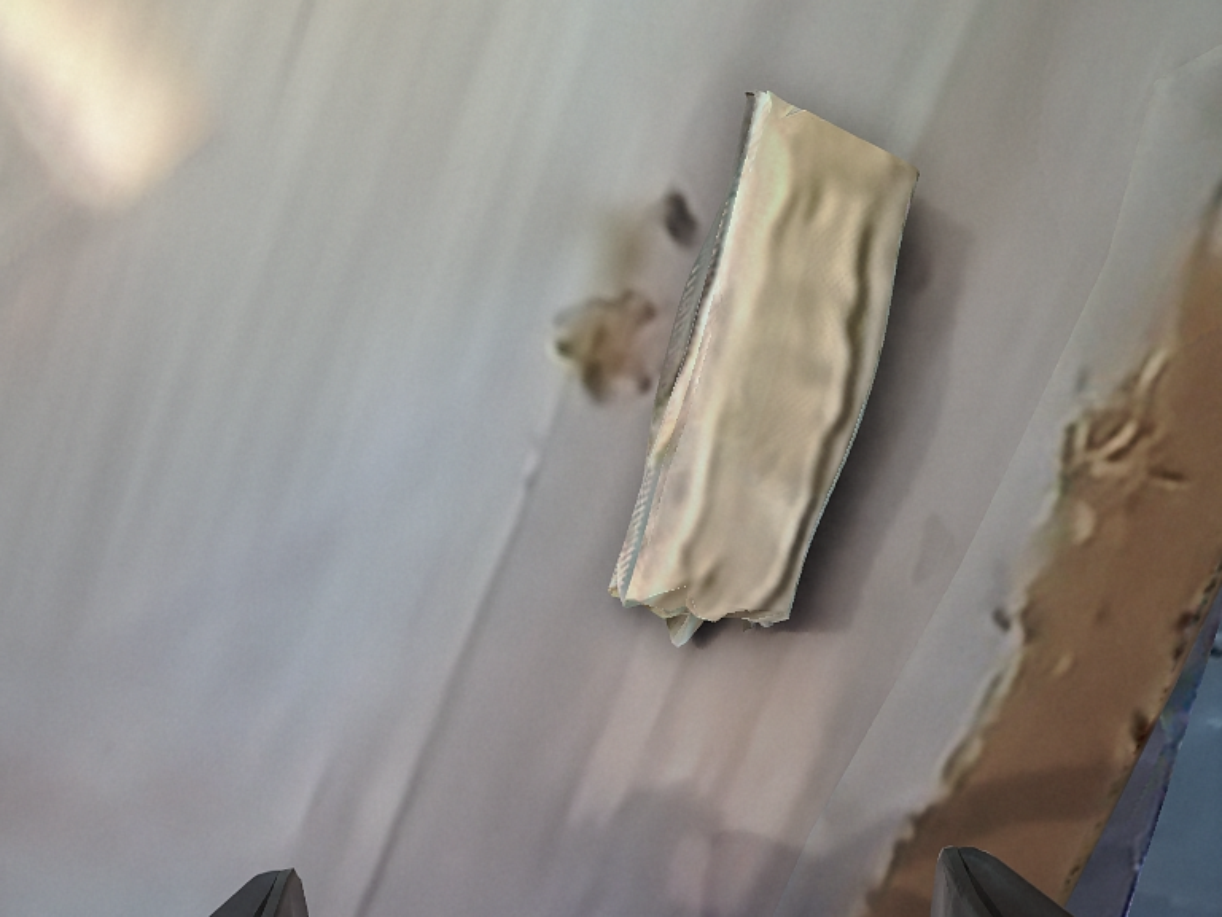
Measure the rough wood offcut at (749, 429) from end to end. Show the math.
Actual span ≈ 6.1 cm
Edges: (682, 644), (843, 129)
Span in pixels = √((843 − 682)² + (644 − 129)²) = 540 px
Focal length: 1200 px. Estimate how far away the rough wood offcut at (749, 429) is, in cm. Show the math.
Distance = focal length × actual span / span in pixels = 1200 × 6.1 / 540 = 13.6 cm
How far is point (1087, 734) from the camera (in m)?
0.154
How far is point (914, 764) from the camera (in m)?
0.153
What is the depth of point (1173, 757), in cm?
31.1
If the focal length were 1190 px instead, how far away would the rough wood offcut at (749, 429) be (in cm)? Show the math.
Distance = focal length × actual span / span in pixels = 1190 × 6.1 / 540 = 13.4 cm
